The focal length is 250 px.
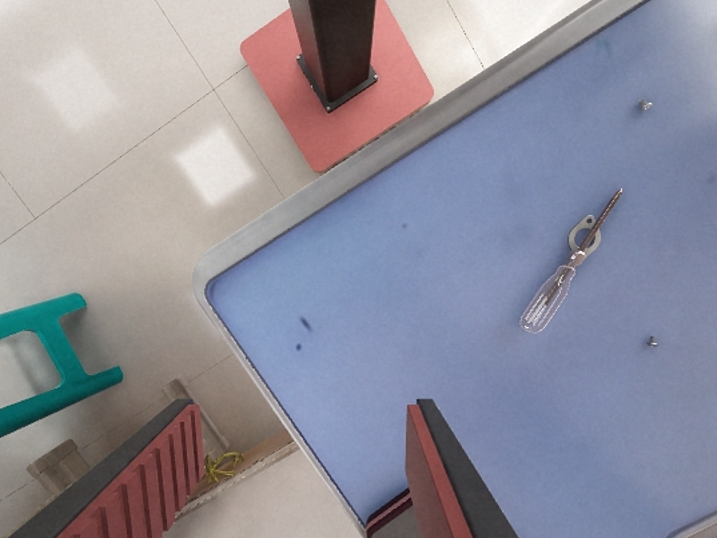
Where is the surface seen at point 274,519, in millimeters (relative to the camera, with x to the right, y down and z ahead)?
(-215, 627, 616)

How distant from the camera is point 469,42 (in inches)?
33.37

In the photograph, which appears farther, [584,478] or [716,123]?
[584,478]

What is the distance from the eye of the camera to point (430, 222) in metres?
0.169

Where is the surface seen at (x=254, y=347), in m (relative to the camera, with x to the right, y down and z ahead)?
(-0.075, 0.056, 0.175)

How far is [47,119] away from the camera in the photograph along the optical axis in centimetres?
83.4

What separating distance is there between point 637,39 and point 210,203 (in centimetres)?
101.0

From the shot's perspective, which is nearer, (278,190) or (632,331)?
(632,331)

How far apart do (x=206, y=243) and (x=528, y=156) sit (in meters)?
0.986

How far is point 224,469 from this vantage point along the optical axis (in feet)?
3.117

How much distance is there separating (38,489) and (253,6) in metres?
2.021

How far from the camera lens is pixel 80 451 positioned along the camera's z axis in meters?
0.964

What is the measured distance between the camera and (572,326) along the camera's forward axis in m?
0.180

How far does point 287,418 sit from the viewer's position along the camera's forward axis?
0.593ft

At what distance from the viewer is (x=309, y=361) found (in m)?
0.177

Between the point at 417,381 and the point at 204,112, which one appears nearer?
the point at 417,381

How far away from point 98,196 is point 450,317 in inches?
49.12
